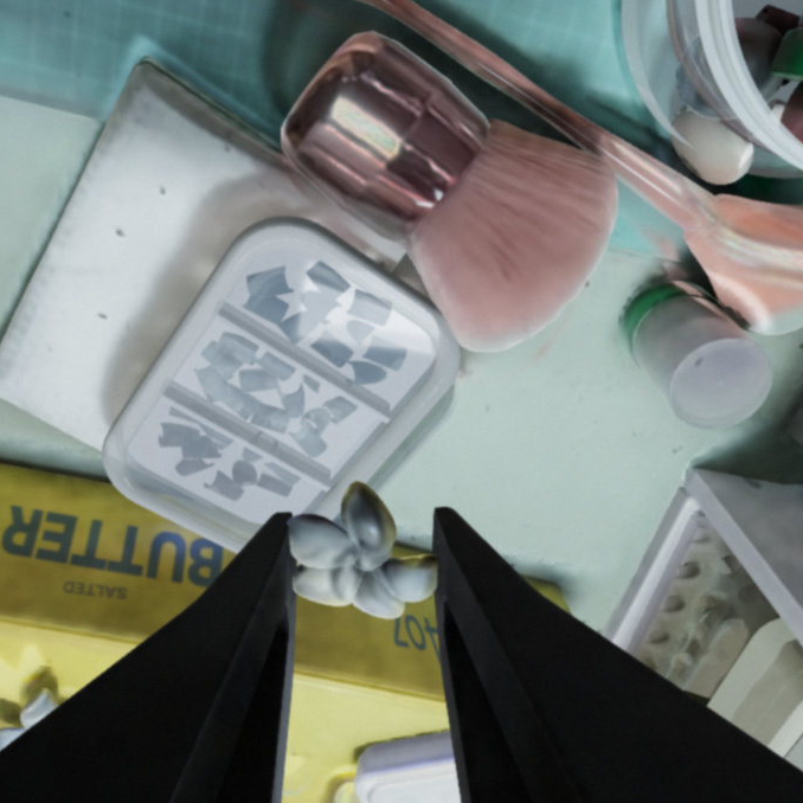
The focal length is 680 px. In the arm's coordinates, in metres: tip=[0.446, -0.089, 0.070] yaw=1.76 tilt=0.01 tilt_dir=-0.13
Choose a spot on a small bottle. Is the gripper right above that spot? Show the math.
Small bottle: at (706, 366)
Where the gripper would land: (359, 361)
Gap right in the picture ≈ 0.089 m
Gap up in the picture ≈ -0.004 m
Picture right, in the arm's axes = (cos(yaw), sin(yaw)) = (cos(1.76), sin(1.76)) = (-0.188, 0.982)
Picture up, in the arm's axes = (-sin(yaw), cos(yaw)) = (-0.982, -0.188)
Move = gap right × picture right + gap up × picture up = 0.089 × (-0.188, 0.982) + (-0.004) × (-0.982, -0.188) = (-0.013, 0.088) m
Target = tip + move = (0.446, -0.089) + (-0.013, 0.088) = (0.433, -0.001) m
Distance to move = √((-0.013)² + 0.088²) = 0.089 m
Lined up (within 0.02 m)? 0.089 ≥ 0.02, so no
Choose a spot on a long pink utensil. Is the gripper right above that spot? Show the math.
Long pink utensil: at (737, 238)
Where the gripper would land: (359, 361)
Gap right in the picture ≈ 0.098 m
Gap up in the picture ≈ 0.025 m
Picture right, in the arm's axes = (cos(yaw), sin(yaw)) = (cos(1.76), sin(1.76)) = (-0.188, 0.982)
Picture up, in the arm's axes = (-sin(yaw), cos(yaw)) = (-0.982, -0.188)
Move = gap right × picture right + gap up × picture up = 0.098 × (-0.188, 0.982) + 0.025 × (-0.982, -0.188) = (-0.043, 0.092) m
Target = tip + move = (0.446, -0.089) + (-0.043, 0.092) = (0.403, 0.003) m
Distance to move = √((-0.043)² + 0.092²) = 0.102 m
Lined up (within 0.02 m)? 0.102 ≥ 0.02, so no
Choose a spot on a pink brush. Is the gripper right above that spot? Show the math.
Pink brush: at (470, 193)
Where the gripper would land: (359, 361)
Gap right in the picture ≈ 0.026 m
Gap up in the picture ≈ 0.043 m
Picture right, in the arm's axes = (cos(yaw), sin(yaw)) = (cos(1.76), sin(1.76)) = (-0.188, 0.982)
Picture up, in the arm's axes = (-sin(yaw), cos(yaw)) = (-0.982, -0.188)
Move = gap right × picture right + gap up × picture up = 0.026 × (-0.188, 0.982) + 0.043 × (-0.982, -0.188) = (-0.047, 0.017) m
Target = tip + move = (0.446, -0.089) + (-0.047, 0.017) = (0.399, -0.072) m
Distance to move = √((-0.047)² + 0.017²) = 0.050 m
Lined up (within 0.02 m)? 0.050 ≥ 0.02, so no
